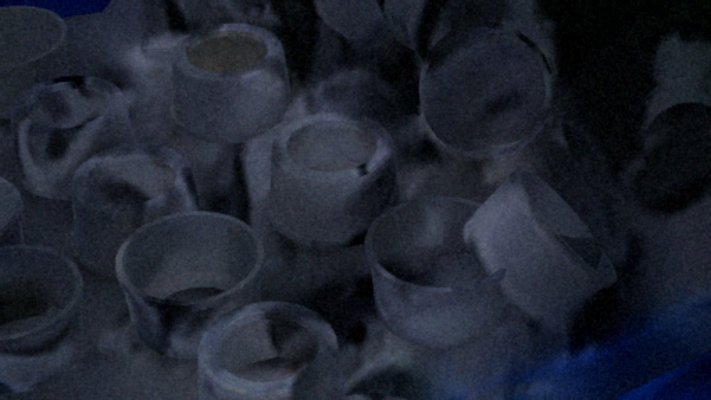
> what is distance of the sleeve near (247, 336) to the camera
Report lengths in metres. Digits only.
0.525
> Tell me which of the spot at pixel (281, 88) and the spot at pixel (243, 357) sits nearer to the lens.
spot at pixel (243, 357)
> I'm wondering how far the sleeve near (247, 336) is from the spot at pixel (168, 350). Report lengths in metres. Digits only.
0.031
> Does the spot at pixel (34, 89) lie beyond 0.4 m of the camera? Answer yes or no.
yes
